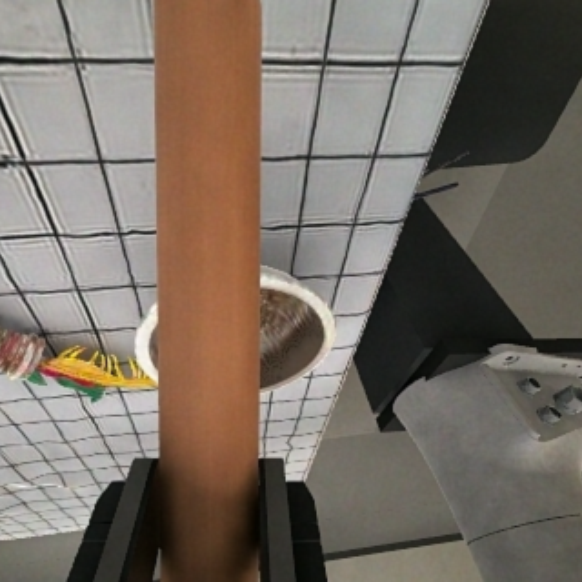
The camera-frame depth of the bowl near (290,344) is 0.30 m.
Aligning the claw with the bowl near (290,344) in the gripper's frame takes 0.04 m to the right and 0.08 m down.
